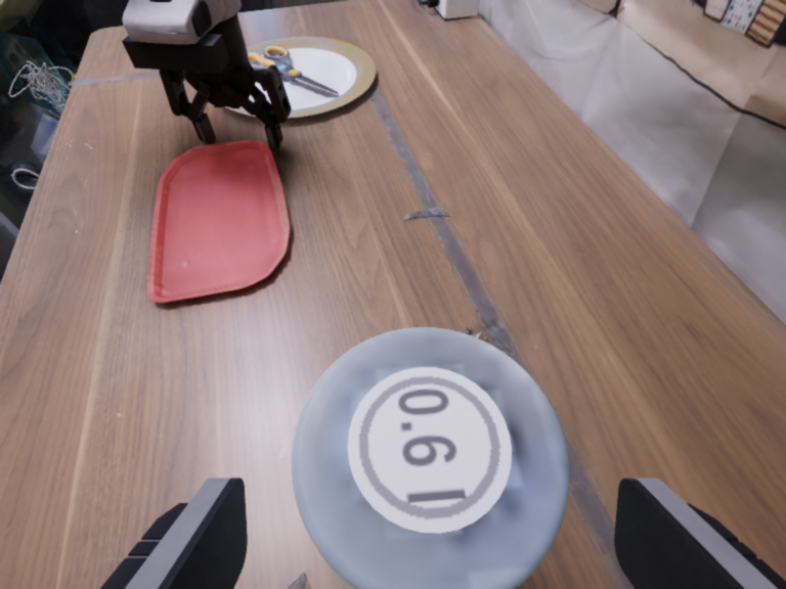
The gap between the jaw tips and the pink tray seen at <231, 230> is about forty-four centimetres.
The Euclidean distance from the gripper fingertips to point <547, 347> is thirty-one centimetres.
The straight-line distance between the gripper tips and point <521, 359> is thirty centimetres.
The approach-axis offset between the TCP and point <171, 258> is thirty-six centimetres.
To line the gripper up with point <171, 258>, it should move twenty-five centimetres left and four centimetres up.
